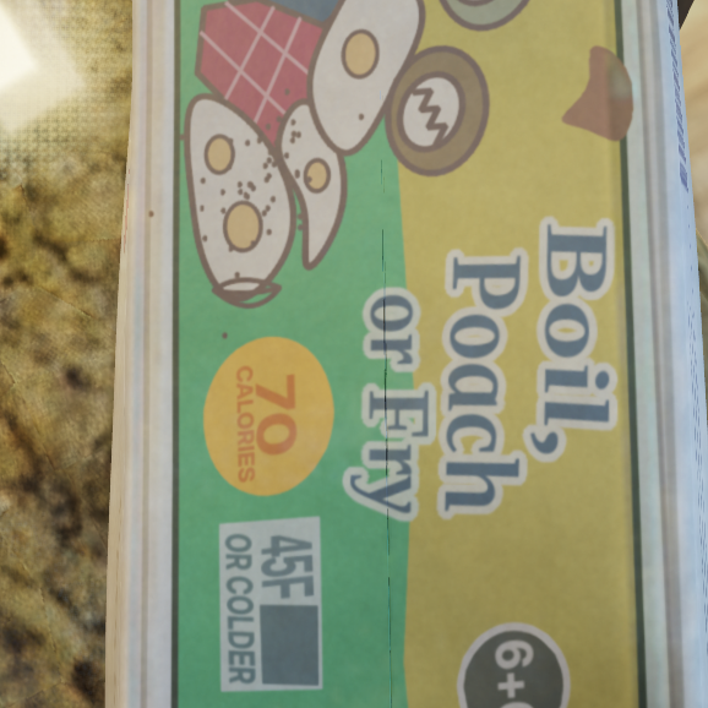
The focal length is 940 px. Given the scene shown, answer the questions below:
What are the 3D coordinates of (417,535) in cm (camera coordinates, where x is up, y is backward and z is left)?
(-2.7, -14.1, -0.9)

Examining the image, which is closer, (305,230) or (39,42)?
(305,230)

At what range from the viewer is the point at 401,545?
0.465ft

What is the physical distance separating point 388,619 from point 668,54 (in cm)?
9.6

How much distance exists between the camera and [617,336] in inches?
5.47

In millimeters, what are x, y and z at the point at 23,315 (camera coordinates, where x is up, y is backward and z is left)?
(9, -224, 78)

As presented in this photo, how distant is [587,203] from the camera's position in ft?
0.463

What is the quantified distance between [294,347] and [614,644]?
0.064m

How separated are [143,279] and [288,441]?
35 millimetres

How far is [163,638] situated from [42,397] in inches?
3.66

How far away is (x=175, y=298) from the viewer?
0.151 metres

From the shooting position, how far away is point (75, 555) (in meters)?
0.217

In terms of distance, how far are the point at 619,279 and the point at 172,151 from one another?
2.91 inches

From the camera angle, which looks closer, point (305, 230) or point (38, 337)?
point (305, 230)

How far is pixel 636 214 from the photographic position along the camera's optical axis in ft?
0.459

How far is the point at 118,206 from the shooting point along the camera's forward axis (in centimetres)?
22.4

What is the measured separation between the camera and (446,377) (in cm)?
14.2

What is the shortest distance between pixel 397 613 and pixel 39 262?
13.1cm

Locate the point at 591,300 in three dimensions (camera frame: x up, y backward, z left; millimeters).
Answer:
(8, -140, -35)

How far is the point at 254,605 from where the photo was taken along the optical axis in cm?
14.5

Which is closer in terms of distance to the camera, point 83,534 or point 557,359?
point 557,359
